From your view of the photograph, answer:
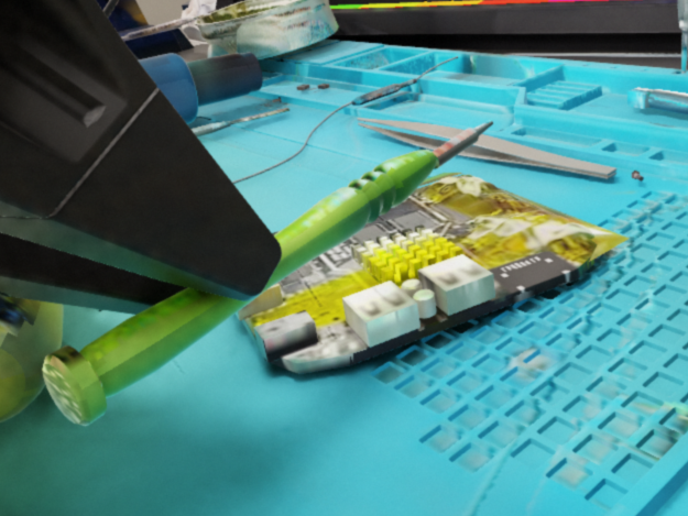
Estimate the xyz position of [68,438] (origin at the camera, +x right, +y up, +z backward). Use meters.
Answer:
(-0.057, -0.037, -0.171)

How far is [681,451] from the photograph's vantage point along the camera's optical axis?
0.130m

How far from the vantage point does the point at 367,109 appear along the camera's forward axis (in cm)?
35.6

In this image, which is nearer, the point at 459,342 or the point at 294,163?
the point at 459,342

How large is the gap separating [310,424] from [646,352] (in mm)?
72

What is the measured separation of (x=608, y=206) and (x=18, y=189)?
17.2cm

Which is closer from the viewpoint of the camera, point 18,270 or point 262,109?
point 18,270

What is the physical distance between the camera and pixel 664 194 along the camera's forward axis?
9.06 inches

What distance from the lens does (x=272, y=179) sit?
0.978 ft

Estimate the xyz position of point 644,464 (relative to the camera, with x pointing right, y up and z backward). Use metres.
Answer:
(0.052, -0.036, -0.135)

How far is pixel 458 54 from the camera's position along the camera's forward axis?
402 mm

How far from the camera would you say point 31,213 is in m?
0.109

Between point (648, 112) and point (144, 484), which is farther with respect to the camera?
point (648, 112)

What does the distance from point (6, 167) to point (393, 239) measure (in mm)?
123

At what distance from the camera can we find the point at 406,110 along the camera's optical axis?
0.356 metres

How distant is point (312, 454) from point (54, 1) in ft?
0.299

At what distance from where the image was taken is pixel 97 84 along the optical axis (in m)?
0.119
